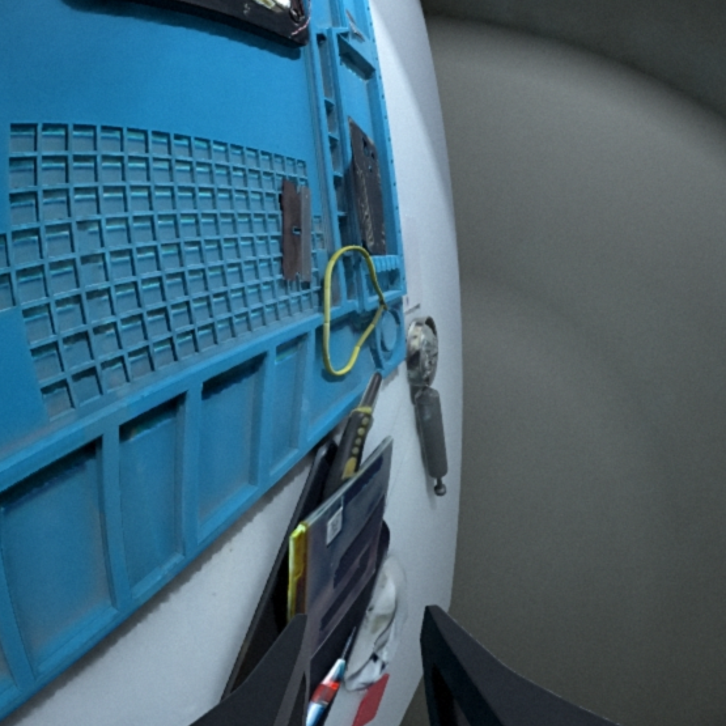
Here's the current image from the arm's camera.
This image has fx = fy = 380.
The range from the camera to the yellow looped wire @ (328, 266) is 15.5 centimetres.
The camera is separated from the single edge razor blade @ (298, 211) by 13.6 centimetres.
Relative to the camera, the small screwdriver @ (334, 674) sits at a depth of 16.4 centimetres.
The depth of the flat battery @ (345, 567) is 16.2 centimetres.
Of the two, the spot at (390, 359) and the spot at (240, 230), the farther is the spot at (390, 359).
In camera coordinates, the spot at (69, 226) has a depth of 6.0 centimetres.
Weighing the spot at (288, 351) against the spot at (75, 505) for camera distance, the nearer is the spot at (75, 505).
The distance of the small screwdriver @ (334, 674) from the flat battery @ (345, 567) is about 7.9 centimetres.
